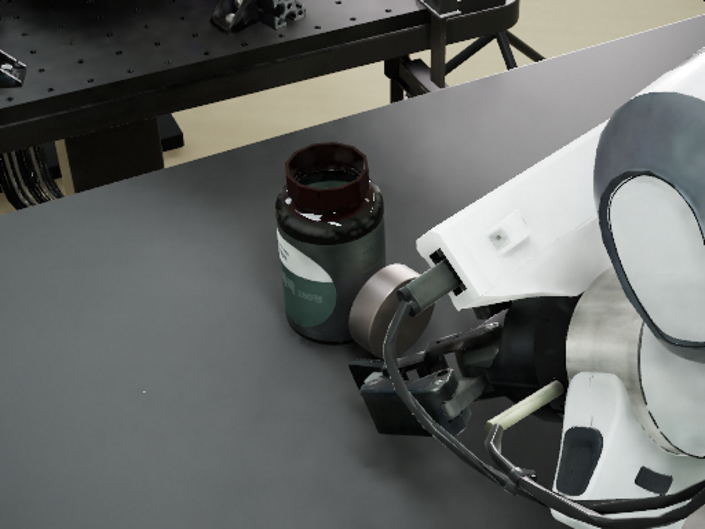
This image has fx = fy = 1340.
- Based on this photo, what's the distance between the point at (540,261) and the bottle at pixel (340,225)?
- Approximately 189mm.
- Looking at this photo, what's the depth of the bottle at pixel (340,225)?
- That's 759mm.
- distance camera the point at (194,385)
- It's about 797mm away.
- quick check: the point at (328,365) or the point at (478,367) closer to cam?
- The point at (478,367) is closer.
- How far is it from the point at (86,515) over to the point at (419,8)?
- Roughly 514mm.
